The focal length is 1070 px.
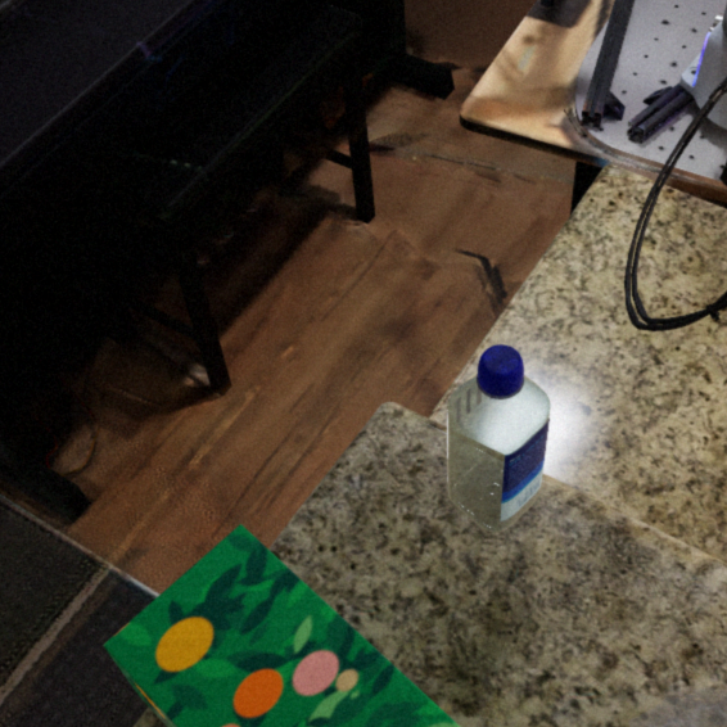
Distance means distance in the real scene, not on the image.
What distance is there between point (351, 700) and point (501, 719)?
0.139 m

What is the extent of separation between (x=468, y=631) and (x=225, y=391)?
1391 mm

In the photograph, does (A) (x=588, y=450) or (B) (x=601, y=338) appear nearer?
(A) (x=588, y=450)

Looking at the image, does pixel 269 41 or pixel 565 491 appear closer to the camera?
pixel 565 491

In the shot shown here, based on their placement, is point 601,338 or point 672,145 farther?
point 672,145

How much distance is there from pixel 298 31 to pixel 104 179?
479 millimetres

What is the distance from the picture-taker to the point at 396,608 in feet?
2.620

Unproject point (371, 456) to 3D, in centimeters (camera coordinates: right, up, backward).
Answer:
(0.7, -7.7, -87.9)

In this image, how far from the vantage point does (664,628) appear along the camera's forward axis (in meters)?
0.774

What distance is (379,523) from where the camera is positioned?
842 mm

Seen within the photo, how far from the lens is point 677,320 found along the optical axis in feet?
2.918

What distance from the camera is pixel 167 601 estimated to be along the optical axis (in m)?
0.709

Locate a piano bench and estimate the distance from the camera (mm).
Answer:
(206, 145), 1822 mm

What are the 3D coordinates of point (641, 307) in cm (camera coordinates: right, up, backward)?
(24.2, 4.9, -92.6)

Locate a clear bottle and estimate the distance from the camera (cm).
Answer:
(492, 456), 73.4 cm

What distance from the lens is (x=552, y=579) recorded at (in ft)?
2.634

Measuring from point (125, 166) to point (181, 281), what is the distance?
222 mm

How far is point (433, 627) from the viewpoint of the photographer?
31.00 inches

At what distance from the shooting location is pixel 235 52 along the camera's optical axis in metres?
1.964
